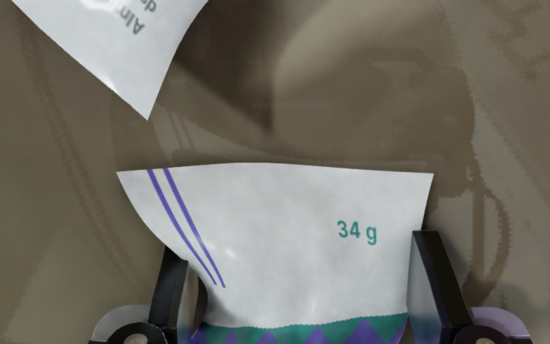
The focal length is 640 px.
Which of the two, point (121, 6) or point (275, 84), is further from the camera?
point (275, 84)

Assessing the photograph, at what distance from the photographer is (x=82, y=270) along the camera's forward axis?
179 mm

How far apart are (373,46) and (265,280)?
0.202 ft

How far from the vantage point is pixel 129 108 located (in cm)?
15.4

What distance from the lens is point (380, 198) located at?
0.534 ft

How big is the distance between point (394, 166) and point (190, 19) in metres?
0.076

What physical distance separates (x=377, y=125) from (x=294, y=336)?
0.058m

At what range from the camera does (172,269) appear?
153mm

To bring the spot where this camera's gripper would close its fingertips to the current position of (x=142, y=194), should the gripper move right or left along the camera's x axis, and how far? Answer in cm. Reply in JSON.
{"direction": "left", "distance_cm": 3.7}

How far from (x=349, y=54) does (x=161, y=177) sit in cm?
5.1

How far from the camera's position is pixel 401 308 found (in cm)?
17.3

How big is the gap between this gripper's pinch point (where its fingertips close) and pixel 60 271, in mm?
67

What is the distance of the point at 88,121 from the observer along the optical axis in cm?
15.6

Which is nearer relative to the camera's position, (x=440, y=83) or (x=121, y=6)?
(x=121, y=6)

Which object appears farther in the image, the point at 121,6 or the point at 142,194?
the point at 142,194

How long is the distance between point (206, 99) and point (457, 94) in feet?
0.196

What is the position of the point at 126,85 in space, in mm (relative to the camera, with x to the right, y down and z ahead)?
(-24, -14, 102)

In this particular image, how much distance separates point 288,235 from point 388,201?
27 millimetres

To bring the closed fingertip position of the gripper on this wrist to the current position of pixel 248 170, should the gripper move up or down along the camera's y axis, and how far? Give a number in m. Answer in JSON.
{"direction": "up", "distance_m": 0.022}

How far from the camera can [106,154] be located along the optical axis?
16.1cm

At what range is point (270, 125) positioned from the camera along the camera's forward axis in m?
0.157

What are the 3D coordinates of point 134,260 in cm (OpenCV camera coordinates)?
(-3.9, 2.4, 17.7)

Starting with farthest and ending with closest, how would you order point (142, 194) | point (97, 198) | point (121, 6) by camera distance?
point (97, 198)
point (142, 194)
point (121, 6)

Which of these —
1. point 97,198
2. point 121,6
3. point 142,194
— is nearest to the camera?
point 121,6

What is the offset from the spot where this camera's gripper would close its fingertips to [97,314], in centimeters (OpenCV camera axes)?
(-5.9, 2.0, 1.0)

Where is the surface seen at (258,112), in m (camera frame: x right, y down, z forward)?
(-0.004, -0.014, 0.155)

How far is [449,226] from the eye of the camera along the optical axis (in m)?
0.172
